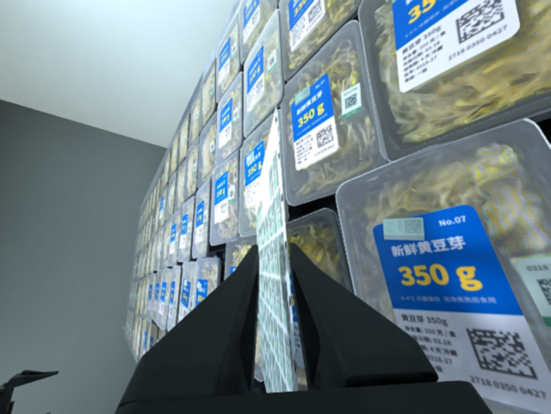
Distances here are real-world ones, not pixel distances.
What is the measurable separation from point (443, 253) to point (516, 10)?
5.61 inches

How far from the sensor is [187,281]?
49.0 cm

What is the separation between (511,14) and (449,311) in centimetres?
17.4

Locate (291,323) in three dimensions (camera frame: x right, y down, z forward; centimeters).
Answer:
(0.8, 5.7, 9.4)

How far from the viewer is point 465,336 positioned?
0.355 feet

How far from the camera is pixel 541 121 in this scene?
0.430 feet

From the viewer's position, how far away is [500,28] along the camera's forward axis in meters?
0.112

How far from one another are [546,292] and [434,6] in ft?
0.635

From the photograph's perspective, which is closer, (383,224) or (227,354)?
(227,354)

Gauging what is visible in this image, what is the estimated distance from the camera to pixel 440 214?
0.408ft

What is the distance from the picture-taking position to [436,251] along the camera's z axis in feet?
0.402

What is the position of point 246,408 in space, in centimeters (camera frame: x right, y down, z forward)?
(-0.5, 3.7, 3.5)

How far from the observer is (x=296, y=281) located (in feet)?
0.338

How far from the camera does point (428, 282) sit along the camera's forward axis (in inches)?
4.86

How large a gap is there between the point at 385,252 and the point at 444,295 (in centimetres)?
4.0

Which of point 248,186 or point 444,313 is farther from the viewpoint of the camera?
point 248,186

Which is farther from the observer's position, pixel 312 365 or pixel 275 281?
pixel 275 281
